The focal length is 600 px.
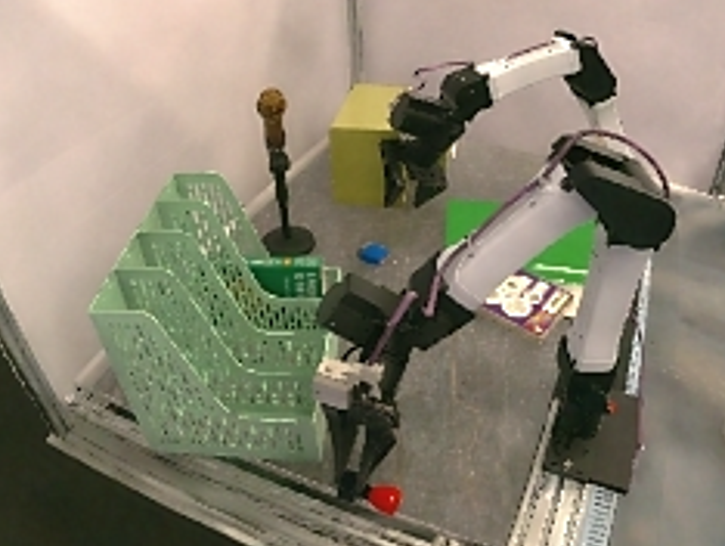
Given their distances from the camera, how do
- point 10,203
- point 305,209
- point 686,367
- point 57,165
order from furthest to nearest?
point 305,209
point 686,367
point 57,165
point 10,203

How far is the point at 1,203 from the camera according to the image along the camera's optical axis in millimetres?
733

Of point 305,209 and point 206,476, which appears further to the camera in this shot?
point 305,209

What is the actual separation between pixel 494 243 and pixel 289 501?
449mm

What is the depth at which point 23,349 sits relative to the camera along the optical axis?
0.778 m

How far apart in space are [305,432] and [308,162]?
89.4 centimetres

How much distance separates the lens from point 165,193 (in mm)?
870

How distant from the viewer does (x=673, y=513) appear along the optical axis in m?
0.694

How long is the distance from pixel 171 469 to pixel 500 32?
49.74 inches

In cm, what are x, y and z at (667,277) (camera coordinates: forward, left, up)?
(110.6, -61.7, 0.9)

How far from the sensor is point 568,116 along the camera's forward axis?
4.855 ft

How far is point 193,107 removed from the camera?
1.086 m

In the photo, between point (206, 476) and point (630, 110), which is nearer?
point (206, 476)

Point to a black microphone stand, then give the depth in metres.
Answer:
(302, 246), 1.170 metres

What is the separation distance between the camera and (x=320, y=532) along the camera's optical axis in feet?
2.497

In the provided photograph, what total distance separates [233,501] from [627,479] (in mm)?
560

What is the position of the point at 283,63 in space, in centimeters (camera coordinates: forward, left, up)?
(133.5, 18.2, 49.2)

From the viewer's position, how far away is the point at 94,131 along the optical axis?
87.1cm

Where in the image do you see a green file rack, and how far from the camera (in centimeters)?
(131, 296), 73.4 centimeters
